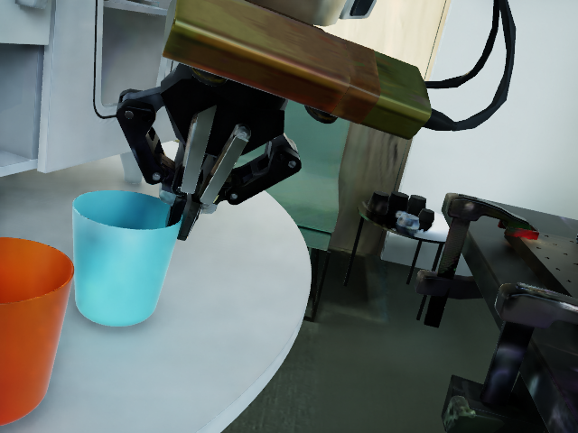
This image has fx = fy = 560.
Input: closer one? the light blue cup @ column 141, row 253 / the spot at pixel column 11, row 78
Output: light blue cup @ column 141, row 253
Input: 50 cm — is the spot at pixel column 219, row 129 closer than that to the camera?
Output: yes
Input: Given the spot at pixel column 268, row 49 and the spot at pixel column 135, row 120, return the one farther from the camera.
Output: spot at pixel column 135, row 120
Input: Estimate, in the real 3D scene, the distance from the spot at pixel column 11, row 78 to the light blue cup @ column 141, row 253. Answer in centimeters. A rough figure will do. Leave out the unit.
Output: 22
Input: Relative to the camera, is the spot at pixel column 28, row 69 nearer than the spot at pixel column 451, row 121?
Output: no
